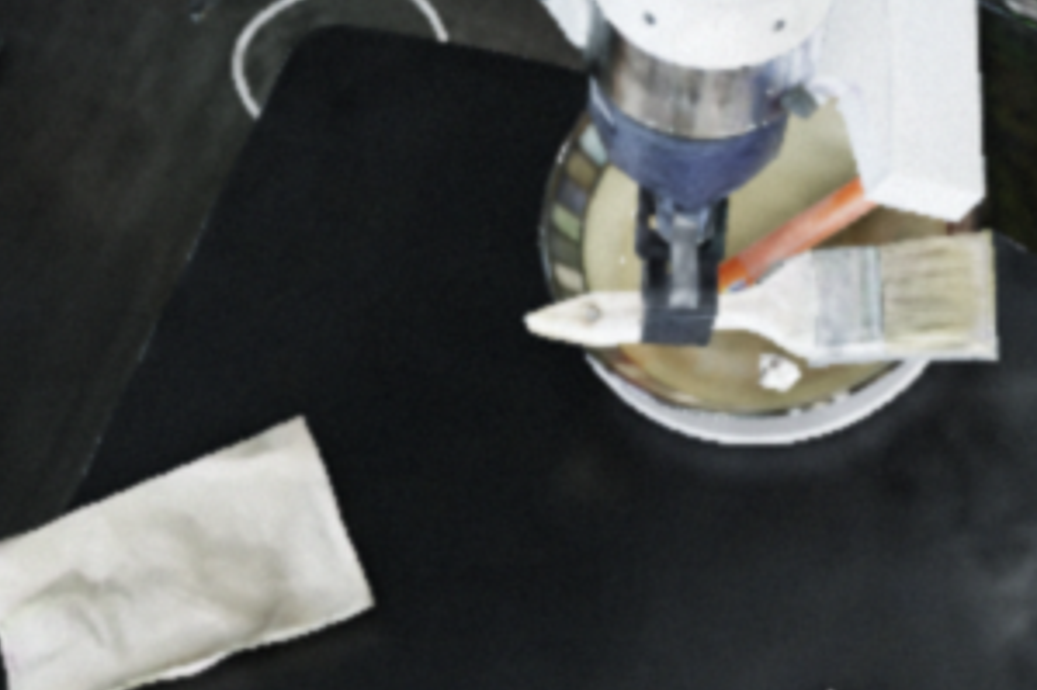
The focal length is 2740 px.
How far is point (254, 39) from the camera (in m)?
2.236
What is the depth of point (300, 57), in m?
1.374
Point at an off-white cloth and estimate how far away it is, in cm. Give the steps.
Position in the image: (140, 577)
Edge pixels: (0, 640), (339, 510)
Size in pixels = sqrt((339 - 0)^2 + (640 - 510)^2) = 363 px
Physical size ≈ 15.7 cm
Depth = focal length * physical size / size in pixels = 2740 * 15.7 / 363 = 118.5 cm
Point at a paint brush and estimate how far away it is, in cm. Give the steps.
Position in the image: (931, 310)
Edge pixels: (852, 246), (857, 363)
Size in pixels = sqrt((857 - 852)^2 + (363 - 246)^2) = 117 px
Physical size ≈ 5.4 cm
Depth = focal length * physical size / size in pixels = 2740 * 5.4 / 117 = 126.5 cm
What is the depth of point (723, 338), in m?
1.262
